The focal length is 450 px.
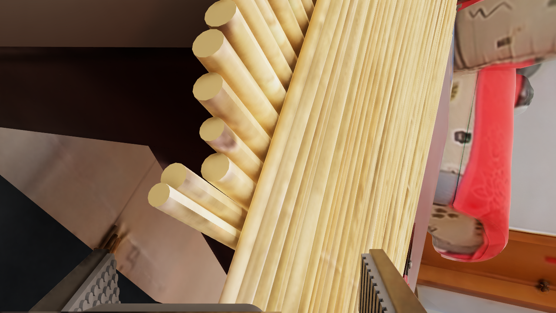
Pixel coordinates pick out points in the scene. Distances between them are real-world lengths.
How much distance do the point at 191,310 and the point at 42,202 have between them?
0.617 m

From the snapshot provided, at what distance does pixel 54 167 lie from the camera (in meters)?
0.601

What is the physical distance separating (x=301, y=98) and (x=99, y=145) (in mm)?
570

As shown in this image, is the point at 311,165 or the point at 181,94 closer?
the point at 311,165

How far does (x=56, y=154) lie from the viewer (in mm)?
601

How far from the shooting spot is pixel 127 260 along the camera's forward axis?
0.746 metres

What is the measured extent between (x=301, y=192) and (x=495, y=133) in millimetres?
1321

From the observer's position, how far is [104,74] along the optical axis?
0.745 feet

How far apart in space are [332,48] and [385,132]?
137 millimetres

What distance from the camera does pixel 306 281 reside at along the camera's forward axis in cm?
18.7

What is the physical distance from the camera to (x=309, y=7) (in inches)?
7.10

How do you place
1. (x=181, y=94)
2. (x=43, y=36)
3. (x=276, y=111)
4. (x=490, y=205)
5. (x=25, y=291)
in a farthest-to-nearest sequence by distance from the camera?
(x=490, y=205)
(x=25, y=291)
(x=43, y=36)
(x=181, y=94)
(x=276, y=111)

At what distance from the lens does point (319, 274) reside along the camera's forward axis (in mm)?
203

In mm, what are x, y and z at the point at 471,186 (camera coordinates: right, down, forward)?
(514, 80, 1194)

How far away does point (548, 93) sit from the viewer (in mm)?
1790

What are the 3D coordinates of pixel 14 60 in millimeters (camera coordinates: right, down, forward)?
(-146, -53, 249)

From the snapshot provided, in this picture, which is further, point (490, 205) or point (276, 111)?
point (490, 205)
